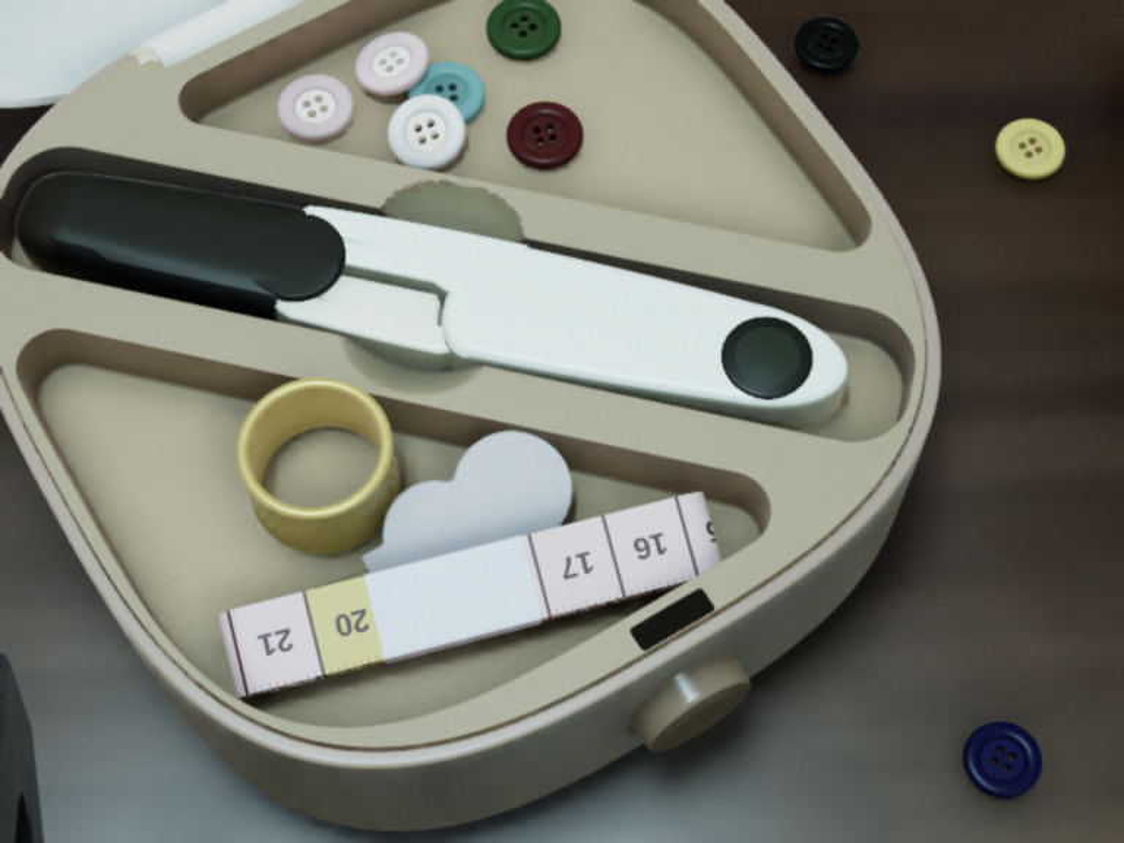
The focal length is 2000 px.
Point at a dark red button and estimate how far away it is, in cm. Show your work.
Pixel: (568, 145)
Endpoints: (506, 135), (583, 135)
Size in pixels = 583 - 506 = 77 px
True size: about 1.1 cm
Distance from the camera = focal length * true size / size in pixels = 2000 * 1.1 / 77 = 28.6 cm
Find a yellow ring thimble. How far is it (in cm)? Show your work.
Pixel: (318, 397)
Endpoints: (292, 382), (347, 548)
Size in pixels = sqrt((347 - 292)^2 + (548 - 382)^2) = 175 px
True size: about 2.3 cm
Distance from the camera = focal length * true size / size in pixels = 2000 * 2.3 / 175 = 26.3 cm
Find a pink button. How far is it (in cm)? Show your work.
Pixel: (322, 84)
Endpoints: (276, 108), (353, 108)
Size in pixels = 353 - 276 = 77 px
True size: about 1.1 cm
Distance from the camera = focal length * true size / size in pixels = 2000 * 1.1 / 77 = 28.6 cm
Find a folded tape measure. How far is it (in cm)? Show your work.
Pixel: (572, 580)
Endpoints: (227, 657), (713, 533)
Size in pixels = sqrt((713 - 227)^2 + (657 - 533)^2) = 502 px
True size: about 6.3 cm
Distance from the camera = focal length * true size / size in pixels = 2000 * 6.3 / 502 = 25.1 cm
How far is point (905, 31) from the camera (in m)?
0.339
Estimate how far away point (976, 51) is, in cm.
33.7
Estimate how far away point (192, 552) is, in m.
0.263
